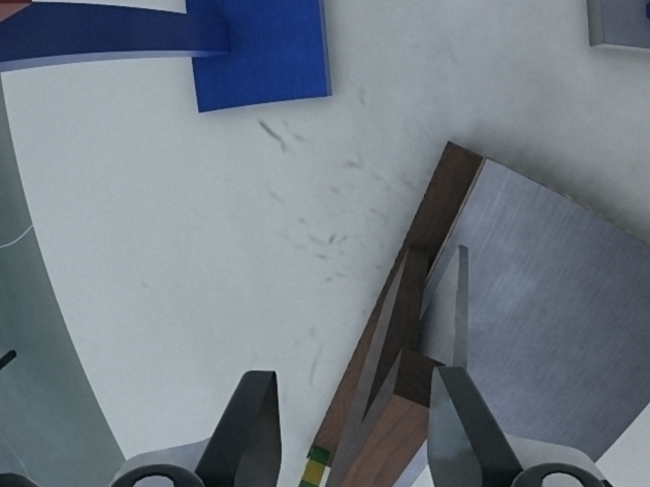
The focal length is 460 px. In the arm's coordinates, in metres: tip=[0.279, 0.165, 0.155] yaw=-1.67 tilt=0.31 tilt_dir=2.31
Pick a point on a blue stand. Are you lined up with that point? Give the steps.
Blue stand: pixel (257, 45)
Spot straight below the gripper: (424, 175)
Offset right in the picture: about -0.104 m
Offset up in the picture: about 0.084 m
Picture right, in the arm's axes = (cos(yaw), sin(yaw)) = (cos(-1.67), sin(-1.67)) = (-0.099, -0.995)
Picture up, in the arm's axes = (-sin(yaw), cos(yaw)) = (0.995, -0.099)
Move = offset right * picture right + offset up * picture up = -0.104 * (-0.099, -0.995) + 0.084 * (0.995, -0.099) = (0.094, 0.095) m
New position = tip + move = (0.279, 0.165) + (0.094, 0.095) = (0.373, 0.260) m
Length of the move = sqrt(0.094^2 + 0.095^2) = 0.134 m
Lined up (within 0.02 m)? 0.134 >= 0.02, so no
